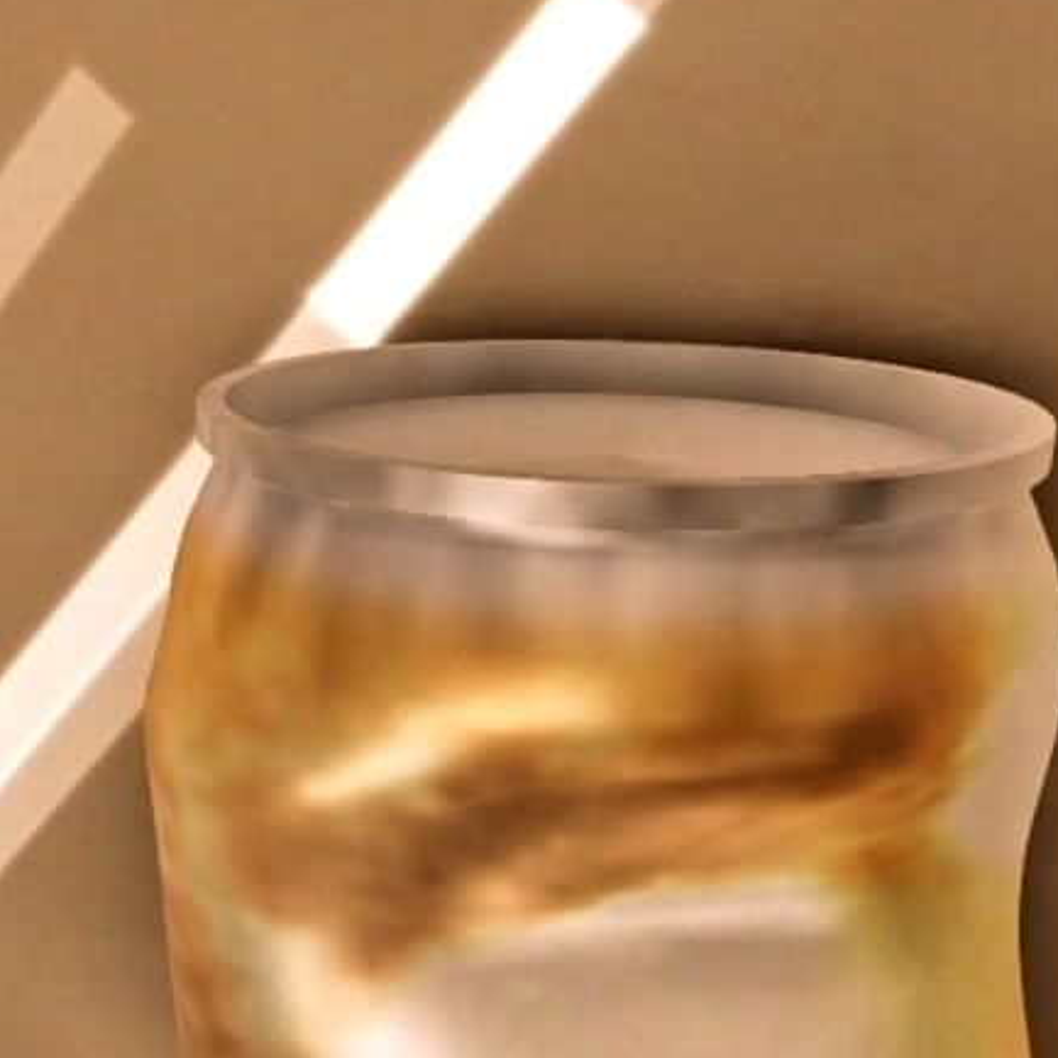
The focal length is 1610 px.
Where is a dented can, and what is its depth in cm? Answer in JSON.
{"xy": [773, 729], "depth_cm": 8.5}
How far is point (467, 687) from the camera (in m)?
0.09
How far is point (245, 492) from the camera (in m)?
0.10
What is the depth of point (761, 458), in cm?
10.9
